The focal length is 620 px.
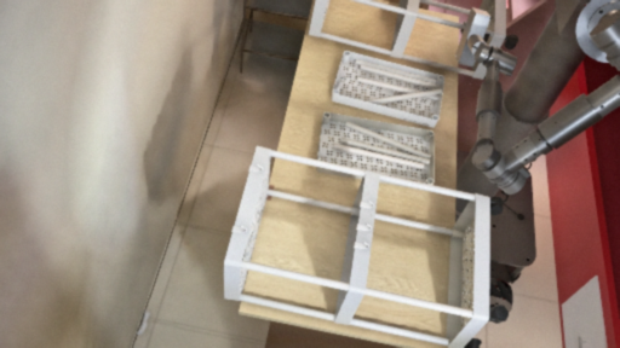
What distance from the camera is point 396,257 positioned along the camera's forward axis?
5.258ft

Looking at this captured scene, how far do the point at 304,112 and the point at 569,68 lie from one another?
75.9cm

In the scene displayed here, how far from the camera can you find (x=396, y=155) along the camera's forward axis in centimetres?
177.8

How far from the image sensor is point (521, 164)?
1.373 meters

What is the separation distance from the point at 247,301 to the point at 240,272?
150 millimetres

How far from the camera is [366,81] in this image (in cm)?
193.0

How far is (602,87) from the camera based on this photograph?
1.273m

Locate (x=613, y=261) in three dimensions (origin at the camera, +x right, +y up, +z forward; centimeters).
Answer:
(110.0, -31.8, 224.2)

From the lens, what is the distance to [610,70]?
9.144ft

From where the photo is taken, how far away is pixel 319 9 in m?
1.932

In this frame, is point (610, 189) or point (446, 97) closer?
point (446, 97)

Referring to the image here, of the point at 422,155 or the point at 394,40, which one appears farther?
the point at 394,40

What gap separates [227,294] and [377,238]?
1.403 feet

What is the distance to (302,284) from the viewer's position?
152.5 centimetres

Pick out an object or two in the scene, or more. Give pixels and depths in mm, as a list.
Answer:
- white perforated tray (411, 132): 1836 mm

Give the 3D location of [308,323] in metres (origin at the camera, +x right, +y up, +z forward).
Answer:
(-0.004, -0.355, 1.469)

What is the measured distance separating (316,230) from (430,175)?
38.1 centimetres

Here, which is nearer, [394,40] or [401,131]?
[401,131]
